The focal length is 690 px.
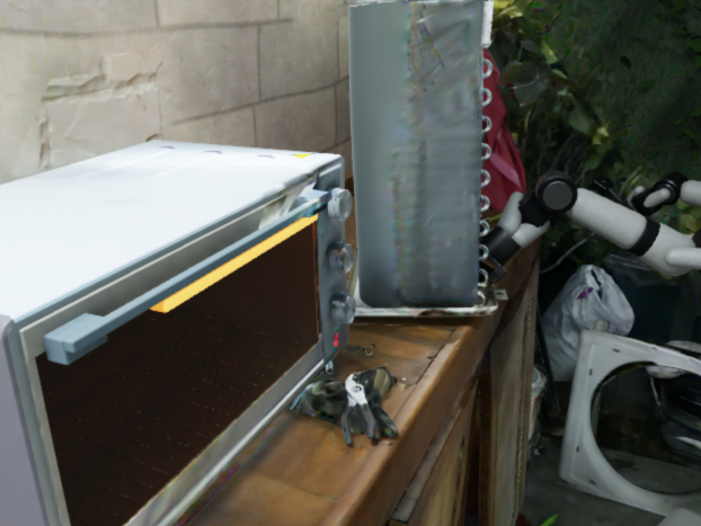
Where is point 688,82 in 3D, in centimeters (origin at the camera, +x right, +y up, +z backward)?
(129.3, 69.0, -265.4)

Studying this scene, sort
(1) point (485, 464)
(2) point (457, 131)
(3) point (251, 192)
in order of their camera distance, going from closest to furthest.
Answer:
(3) point (251, 192)
(2) point (457, 131)
(1) point (485, 464)

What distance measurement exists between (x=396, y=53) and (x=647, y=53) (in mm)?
1991

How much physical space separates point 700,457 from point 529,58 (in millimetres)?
1433

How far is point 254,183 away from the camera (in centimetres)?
80.7

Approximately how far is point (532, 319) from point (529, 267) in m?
0.186

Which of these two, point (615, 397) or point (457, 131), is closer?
point (457, 131)

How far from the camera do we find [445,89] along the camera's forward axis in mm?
1015

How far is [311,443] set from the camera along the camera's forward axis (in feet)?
2.800

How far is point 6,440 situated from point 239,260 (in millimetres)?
286

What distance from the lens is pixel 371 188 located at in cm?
110.4

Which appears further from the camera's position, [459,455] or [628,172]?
[628,172]

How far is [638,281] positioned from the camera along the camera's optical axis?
258.9 centimetres

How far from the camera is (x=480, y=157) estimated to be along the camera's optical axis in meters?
1.043

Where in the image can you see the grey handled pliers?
(355, 393)

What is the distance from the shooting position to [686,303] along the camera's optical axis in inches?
108.41

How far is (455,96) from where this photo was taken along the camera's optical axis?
3.335 feet

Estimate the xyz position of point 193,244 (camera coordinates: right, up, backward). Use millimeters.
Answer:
(-147, 17, -649)
